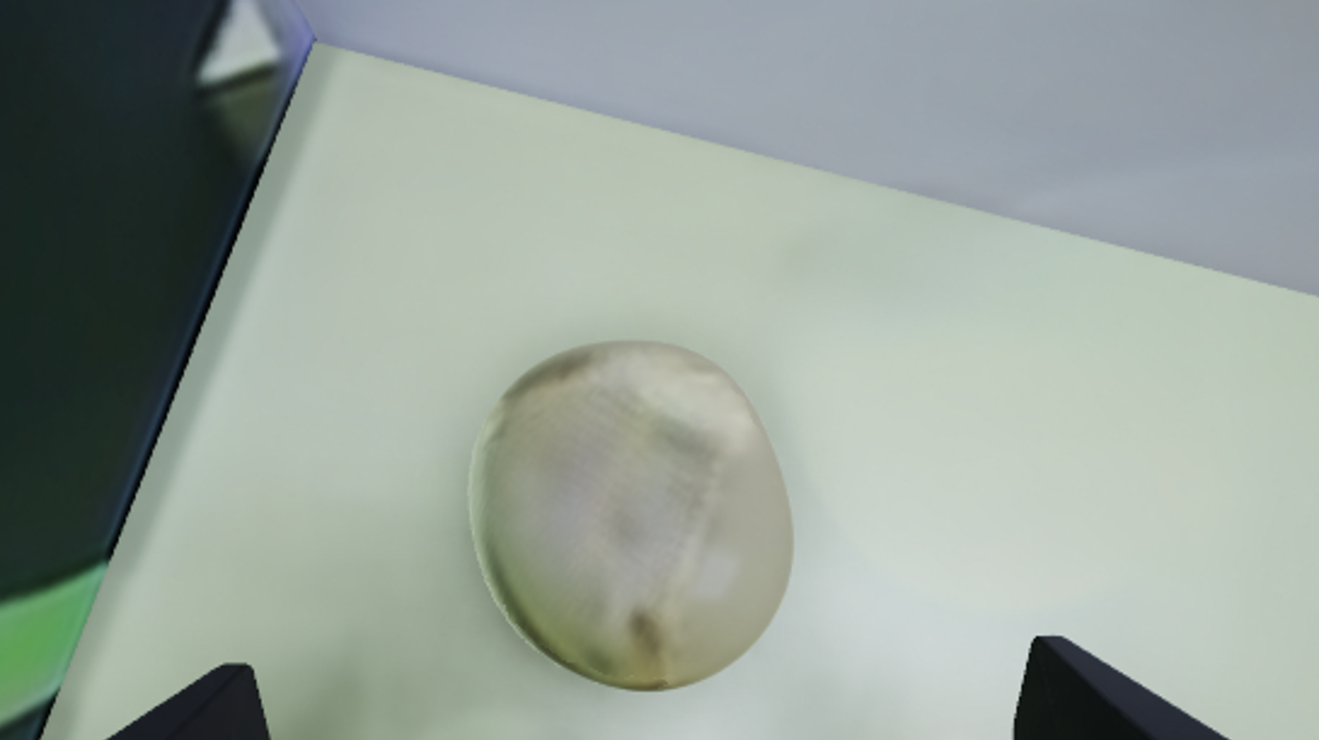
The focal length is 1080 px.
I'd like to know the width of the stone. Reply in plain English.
Width-wise, the stone comes in at 4.7 cm.
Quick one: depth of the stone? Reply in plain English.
From the lens, the stone is about 15.7 cm away.
